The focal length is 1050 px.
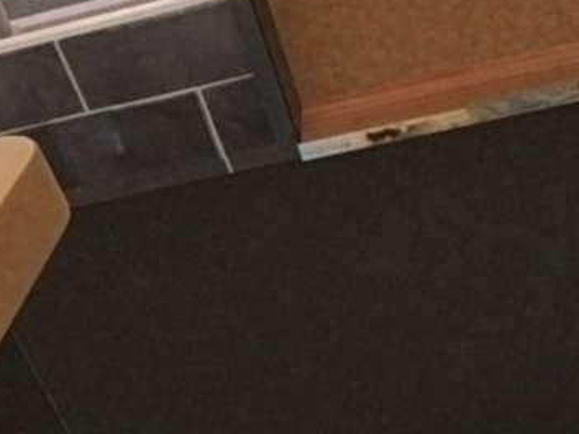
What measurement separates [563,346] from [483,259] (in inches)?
3.70

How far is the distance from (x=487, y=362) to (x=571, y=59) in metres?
0.22

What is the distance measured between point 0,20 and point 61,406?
0.27 metres

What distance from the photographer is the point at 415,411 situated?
721 mm

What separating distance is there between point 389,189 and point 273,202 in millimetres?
68

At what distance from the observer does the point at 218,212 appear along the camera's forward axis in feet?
2.02

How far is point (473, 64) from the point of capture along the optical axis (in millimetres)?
591

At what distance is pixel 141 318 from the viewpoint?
0.67 metres

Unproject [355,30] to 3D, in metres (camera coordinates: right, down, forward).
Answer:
(0.036, -0.104, 0.578)

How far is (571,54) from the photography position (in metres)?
0.57

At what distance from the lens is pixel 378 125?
571 millimetres

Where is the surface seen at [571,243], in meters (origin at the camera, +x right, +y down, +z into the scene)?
(0.168, 0.016, 0.626)

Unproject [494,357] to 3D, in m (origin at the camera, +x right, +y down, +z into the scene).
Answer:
(0.133, 0.091, 0.687)

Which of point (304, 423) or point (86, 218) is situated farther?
point (304, 423)

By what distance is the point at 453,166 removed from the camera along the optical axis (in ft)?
1.94

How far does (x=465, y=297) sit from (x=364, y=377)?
0.09 metres

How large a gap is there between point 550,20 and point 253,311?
0.833 ft

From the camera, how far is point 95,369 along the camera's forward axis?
2.296 ft

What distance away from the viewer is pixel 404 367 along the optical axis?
0.69 meters
